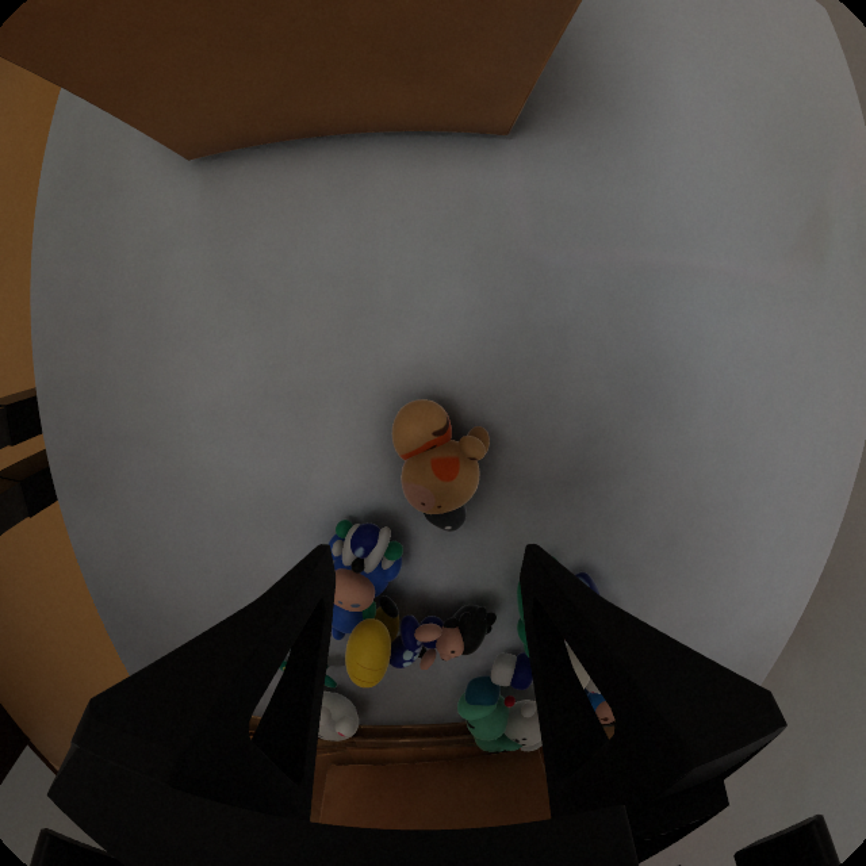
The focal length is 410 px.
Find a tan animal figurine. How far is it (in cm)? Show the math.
Position in the image: (451, 463)
Opposite edges: (416, 508), (449, 416)
Apparent span = √((449 - 416)² + (508 - 416)²) = 98 px
Real span ≈ 4.0 cm
Depth = focal length × real span / apparent span = 410 × 4.0 / 98 = 16.7 cm
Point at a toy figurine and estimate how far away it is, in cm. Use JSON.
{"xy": [452, 635], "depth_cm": 18.8}
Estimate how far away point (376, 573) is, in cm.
18.6
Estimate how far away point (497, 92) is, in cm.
10.8
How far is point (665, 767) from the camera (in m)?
0.034
